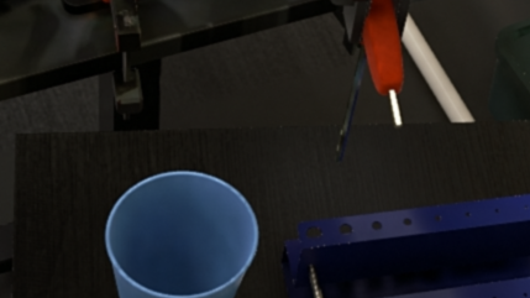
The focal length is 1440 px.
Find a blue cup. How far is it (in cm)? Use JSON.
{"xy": [168, 261], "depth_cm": 95.5}
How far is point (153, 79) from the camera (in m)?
1.767
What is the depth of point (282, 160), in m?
1.081
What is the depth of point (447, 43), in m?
2.461
